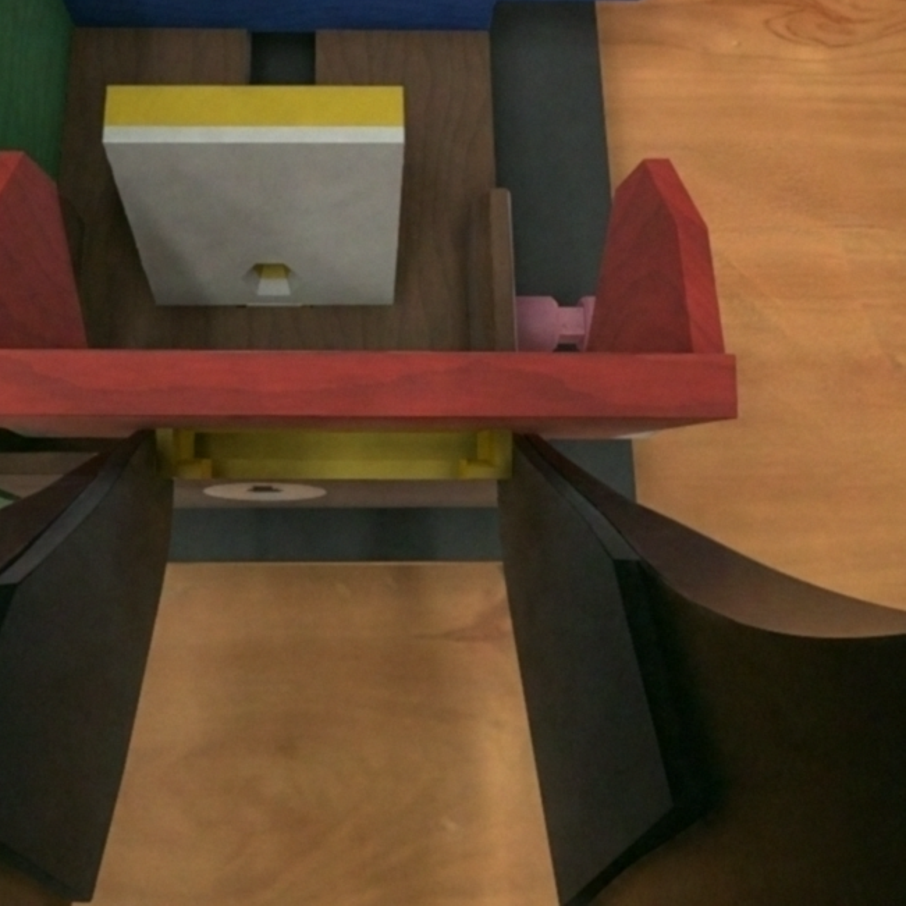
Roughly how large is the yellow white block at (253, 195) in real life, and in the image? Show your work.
Physical span ≈ 5.2 cm
Endpoints: (120, 195), (400, 197)
Span in the image = sqrt((400 - 120)^2 + (197 - 195)^2) = 280 px
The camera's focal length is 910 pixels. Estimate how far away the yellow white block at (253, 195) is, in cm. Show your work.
Distance from the camera = focal length * physical span / span in the image = 910 * 5.2 / 280 = 16.9 cm
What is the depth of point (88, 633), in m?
0.104
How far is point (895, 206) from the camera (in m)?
0.236
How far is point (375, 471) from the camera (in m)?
0.147
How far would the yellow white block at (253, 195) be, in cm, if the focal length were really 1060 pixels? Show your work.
Distance from the camera = focal length * physical span / span in the image = 1060 * 5.2 / 280 = 19.7 cm
